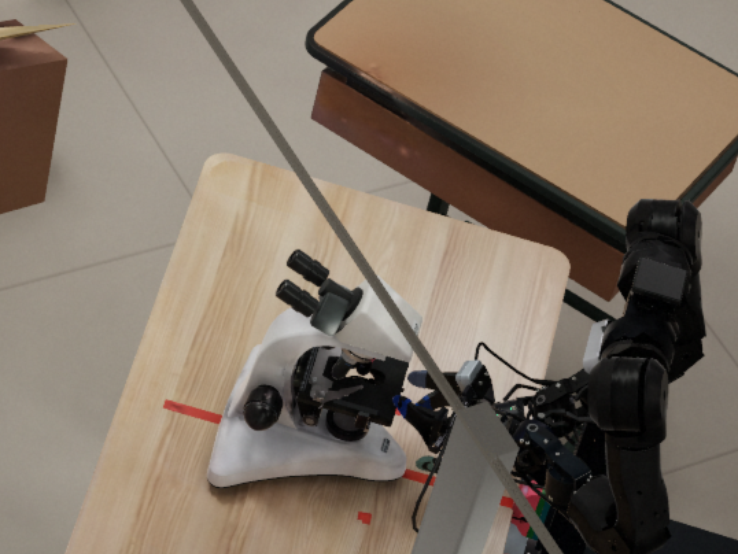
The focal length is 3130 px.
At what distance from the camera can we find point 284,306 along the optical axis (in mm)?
4803

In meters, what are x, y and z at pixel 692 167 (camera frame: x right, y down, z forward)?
(0.532, -0.180, 5.160)

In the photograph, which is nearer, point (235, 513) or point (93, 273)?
point (235, 513)

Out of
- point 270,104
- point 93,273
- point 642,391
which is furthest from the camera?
point 270,104

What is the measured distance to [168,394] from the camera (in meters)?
4.640

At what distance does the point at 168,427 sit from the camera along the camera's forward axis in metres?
4.598

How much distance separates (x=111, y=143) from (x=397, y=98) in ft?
3.252

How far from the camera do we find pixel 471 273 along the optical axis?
4925 millimetres

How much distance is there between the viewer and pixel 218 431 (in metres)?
4.556

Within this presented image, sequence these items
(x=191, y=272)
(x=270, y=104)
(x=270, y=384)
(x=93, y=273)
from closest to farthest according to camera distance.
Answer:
(x=270, y=384) → (x=191, y=272) → (x=93, y=273) → (x=270, y=104)

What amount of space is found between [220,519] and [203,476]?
7.9cm

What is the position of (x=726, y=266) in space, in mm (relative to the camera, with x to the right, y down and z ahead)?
(693, -20, 6076)

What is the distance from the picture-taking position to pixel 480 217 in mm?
5226

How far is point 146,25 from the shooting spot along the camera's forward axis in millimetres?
6222

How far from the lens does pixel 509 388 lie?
15.669 ft

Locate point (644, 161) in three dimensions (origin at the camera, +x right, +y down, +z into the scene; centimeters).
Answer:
(45.2, -19.1, 515.1)

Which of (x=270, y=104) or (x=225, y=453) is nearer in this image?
(x=225, y=453)

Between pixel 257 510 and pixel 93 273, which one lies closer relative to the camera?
pixel 257 510

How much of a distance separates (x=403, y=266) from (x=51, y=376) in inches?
36.34

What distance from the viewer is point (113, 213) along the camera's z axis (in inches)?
230.74

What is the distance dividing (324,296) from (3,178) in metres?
1.507

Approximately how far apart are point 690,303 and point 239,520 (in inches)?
28.22

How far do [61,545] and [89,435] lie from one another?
0.250 m
